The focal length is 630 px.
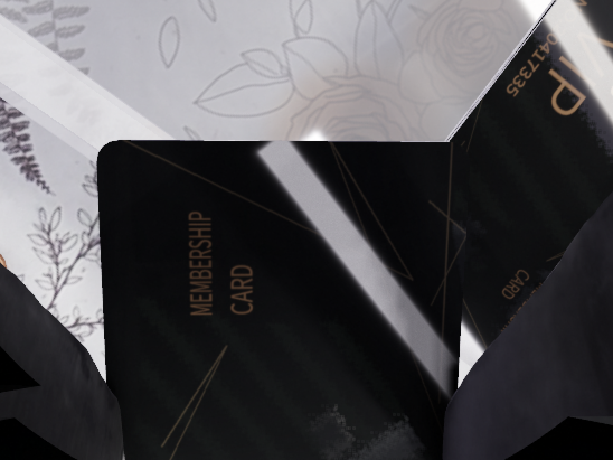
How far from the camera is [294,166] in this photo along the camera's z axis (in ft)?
0.300

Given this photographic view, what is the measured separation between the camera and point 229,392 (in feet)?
0.318

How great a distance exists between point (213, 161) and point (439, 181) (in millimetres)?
33

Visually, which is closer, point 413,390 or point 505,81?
point 413,390

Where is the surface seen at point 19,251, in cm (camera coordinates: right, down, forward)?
(-7.8, 0.6, 17.0)

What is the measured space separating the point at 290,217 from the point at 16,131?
0.105m

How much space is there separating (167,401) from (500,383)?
4.9 cm

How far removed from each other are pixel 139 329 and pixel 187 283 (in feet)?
0.033

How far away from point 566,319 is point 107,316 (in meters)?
0.063

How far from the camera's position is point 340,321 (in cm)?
9.6

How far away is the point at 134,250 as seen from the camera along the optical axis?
9.2cm

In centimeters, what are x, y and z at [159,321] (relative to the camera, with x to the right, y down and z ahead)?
(-2.2, 1.4, 9.4)

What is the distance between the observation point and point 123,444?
0.319 feet

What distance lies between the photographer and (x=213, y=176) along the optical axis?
3.57 inches

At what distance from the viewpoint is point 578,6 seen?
139 mm

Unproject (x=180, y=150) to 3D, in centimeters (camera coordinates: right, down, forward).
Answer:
(-1.8, -1.1, 9.0)

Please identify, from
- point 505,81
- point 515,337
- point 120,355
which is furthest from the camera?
point 505,81

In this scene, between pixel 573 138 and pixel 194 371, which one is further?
pixel 573 138

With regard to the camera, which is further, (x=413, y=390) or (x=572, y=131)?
(x=572, y=131)

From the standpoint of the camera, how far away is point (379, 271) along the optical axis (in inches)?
3.75

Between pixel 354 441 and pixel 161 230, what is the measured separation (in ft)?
0.146

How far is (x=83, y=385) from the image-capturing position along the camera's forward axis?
0.082 m

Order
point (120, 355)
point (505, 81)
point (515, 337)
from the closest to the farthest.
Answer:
point (515, 337)
point (120, 355)
point (505, 81)
